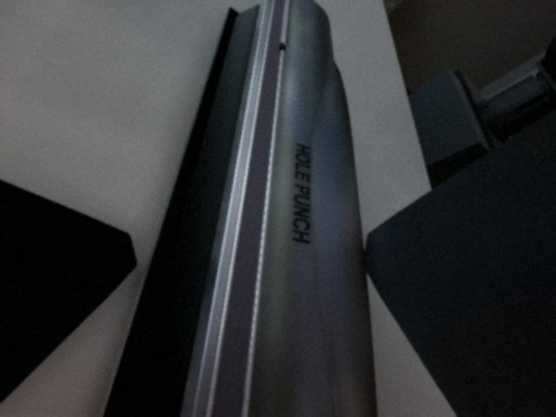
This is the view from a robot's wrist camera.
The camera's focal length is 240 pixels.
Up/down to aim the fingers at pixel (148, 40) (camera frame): up
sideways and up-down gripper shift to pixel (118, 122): 5.3 centimetres left and 3.6 centimetres up
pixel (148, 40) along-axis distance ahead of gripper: 7.1 centimetres
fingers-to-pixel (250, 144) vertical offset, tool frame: 3.0 centimetres up
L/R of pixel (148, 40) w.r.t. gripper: left
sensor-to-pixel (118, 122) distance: 9.4 centimetres
